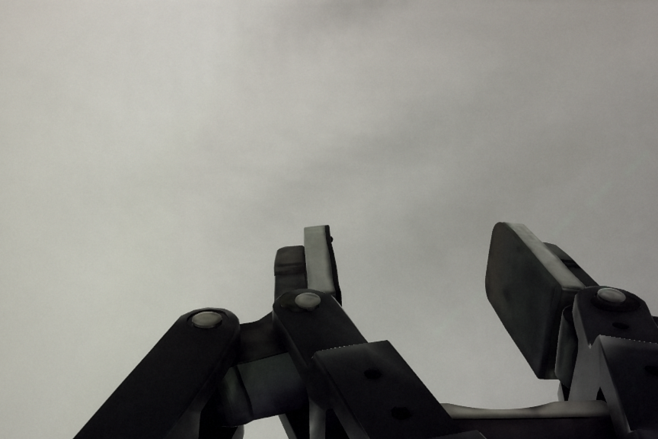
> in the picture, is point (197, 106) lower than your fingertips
no
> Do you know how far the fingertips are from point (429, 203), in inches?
11.1 in
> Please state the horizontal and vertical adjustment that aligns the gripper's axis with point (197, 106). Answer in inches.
left 3.2 in, down 0.8 in
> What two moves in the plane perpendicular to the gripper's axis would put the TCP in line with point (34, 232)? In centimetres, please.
left 19.7 cm, down 10.8 cm
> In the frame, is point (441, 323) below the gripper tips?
yes
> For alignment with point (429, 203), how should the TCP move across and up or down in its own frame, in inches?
right 2.8 in, down 3.4 in
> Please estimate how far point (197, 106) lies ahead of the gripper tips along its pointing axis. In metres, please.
0.264 m
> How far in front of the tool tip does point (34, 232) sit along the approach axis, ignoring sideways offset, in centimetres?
26.4 cm
